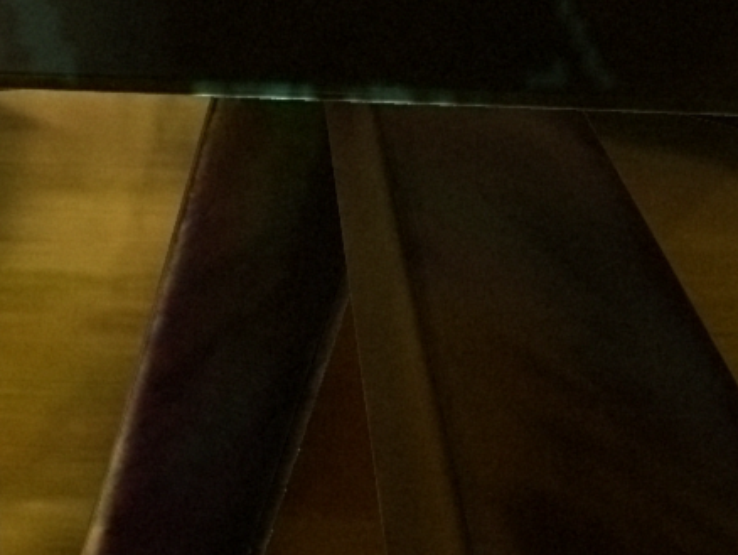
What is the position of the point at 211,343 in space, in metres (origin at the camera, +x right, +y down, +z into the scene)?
(-0.097, 0.040, 0.948)

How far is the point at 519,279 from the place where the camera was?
481mm

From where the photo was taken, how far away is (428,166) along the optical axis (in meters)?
0.549

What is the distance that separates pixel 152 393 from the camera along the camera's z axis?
961 millimetres

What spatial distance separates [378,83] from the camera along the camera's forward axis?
0.108 metres

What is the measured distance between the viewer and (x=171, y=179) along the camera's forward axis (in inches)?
37.22

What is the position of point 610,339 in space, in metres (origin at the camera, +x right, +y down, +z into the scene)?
(0.071, 0.018, 0.460)

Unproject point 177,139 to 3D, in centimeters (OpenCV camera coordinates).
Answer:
(-11.6, -8.3, 93.4)

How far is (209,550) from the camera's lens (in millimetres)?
1017

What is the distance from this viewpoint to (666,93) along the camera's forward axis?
110 millimetres

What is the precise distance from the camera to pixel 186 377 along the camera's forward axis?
3.142 feet

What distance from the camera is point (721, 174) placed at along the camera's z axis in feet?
3.190
